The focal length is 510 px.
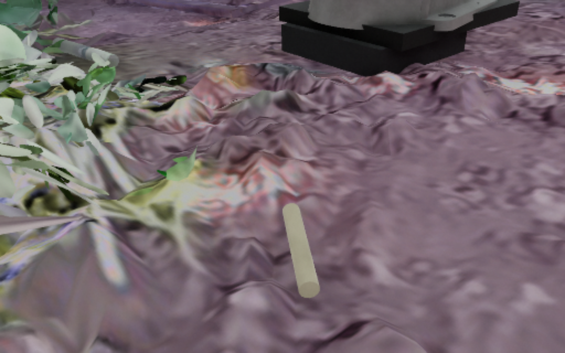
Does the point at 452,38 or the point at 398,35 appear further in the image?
the point at 452,38

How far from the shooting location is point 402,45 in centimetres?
45.0

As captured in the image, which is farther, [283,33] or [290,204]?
[283,33]

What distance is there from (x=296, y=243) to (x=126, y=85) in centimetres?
30.9

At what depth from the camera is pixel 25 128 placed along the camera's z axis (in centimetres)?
31.4

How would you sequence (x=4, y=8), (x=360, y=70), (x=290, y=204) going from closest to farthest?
1. (x=290, y=204)
2. (x=360, y=70)
3. (x=4, y=8)

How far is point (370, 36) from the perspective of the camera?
18.68 inches

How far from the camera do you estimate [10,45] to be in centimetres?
40.0

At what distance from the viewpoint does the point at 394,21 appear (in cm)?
47.3

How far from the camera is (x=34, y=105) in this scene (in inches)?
12.66

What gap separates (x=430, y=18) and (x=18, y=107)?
35.9 centimetres

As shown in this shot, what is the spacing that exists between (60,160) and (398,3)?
13.09 inches

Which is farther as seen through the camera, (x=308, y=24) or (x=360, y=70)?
(x=308, y=24)

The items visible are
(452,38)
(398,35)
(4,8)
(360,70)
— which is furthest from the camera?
(4,8)

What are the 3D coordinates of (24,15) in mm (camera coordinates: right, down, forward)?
(-380, -237, 748)

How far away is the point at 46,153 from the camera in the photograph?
281 millimetres

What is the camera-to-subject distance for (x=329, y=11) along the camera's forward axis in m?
0.493

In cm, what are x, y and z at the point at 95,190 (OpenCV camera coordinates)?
(-9.9, 0.7, 26.9)

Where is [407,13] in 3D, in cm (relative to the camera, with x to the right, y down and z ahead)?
(11.6, -15.1, 47.1)

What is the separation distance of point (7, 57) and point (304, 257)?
30.2 cm

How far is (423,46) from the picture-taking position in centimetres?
49.7

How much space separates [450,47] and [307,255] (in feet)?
1.262

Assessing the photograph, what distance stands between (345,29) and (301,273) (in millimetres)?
339
